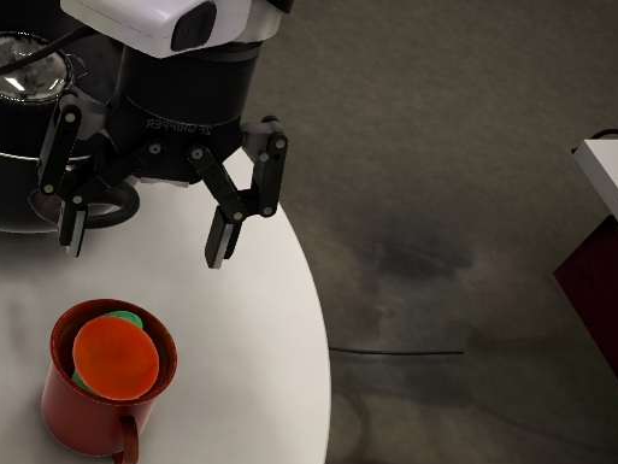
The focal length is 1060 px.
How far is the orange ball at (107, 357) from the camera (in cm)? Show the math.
Physical size ≈ 5.6 cm
Edge pixels: (73, 357), (157, 357)
Apparent size = 157 - 73 = 84 px
Distance from the camera = focal length * physical size / apparent size = 1060 * 5.6 / 84 = 70.7 cm
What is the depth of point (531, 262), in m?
2.278
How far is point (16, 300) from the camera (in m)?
0.852
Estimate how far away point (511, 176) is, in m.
2.463
